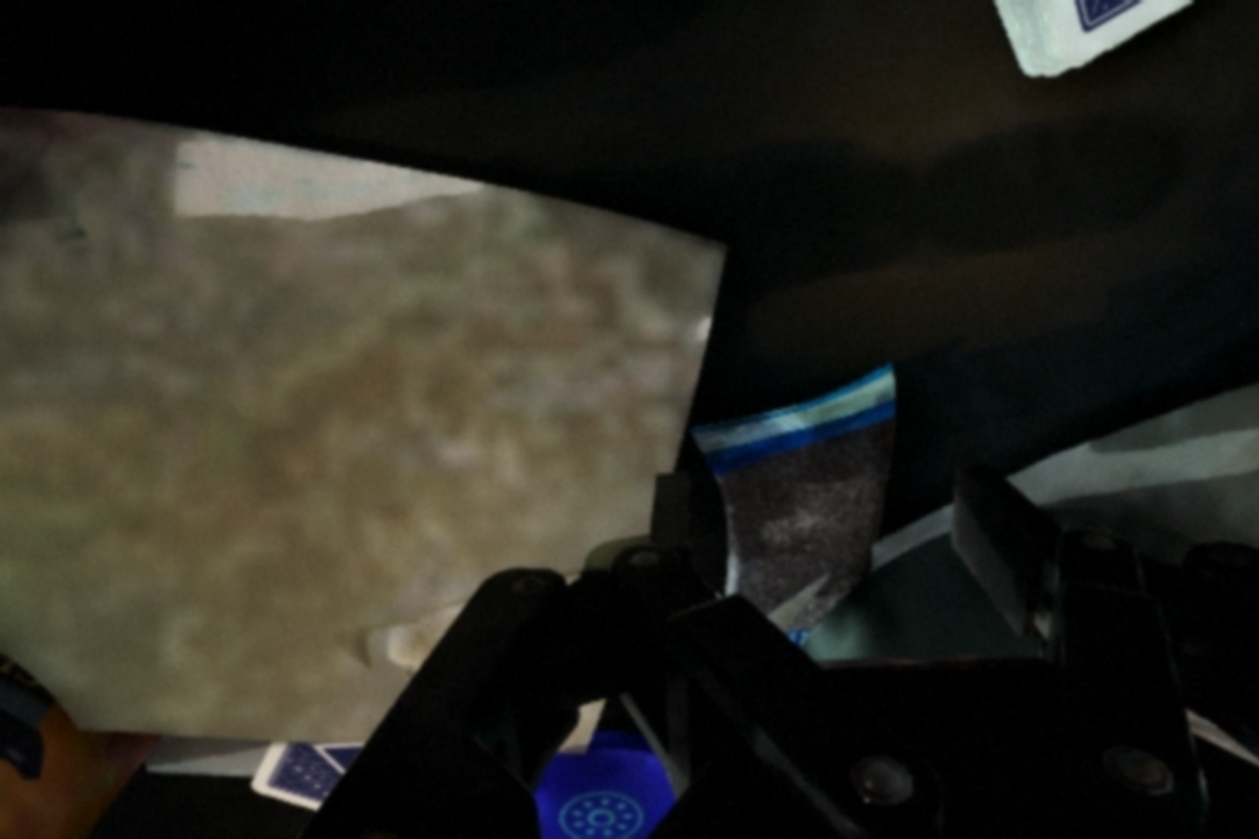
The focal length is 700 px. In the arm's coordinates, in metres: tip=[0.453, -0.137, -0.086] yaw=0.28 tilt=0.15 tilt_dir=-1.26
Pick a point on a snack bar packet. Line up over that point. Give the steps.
Snack bar packet: at (782, 541)
Spot straight below the gripper: (808, 472)
Error right in the picture ≈ -0.007 m
Error up in the picture ≈ -0.020 m
Picture right, in the arm's axes = (cos(yaw), sin(yaw)) = (cos(0.28), sin(0.28)) = (0.961, 0.276)
Picture up, in the arm's axes = (-sin(yaw), cos(yaw)) = (-0.276, 0.961)
Move = error right × picture right + error up × picture up = -0.007 × (0.961, 0.276) + (-0.020) × (-0.276, 0.961) = (-0.001, -0.021) m
New position = tip + move = (0.453, -0.137) + (-0.001, -0.021) = (0.452, -0.158) m
Length of the move = √((-0.001)² + (-0.021)²) = 0.021 m
Lined up already (within 0.02 m)? 0.021 ≥ 0.02, so no
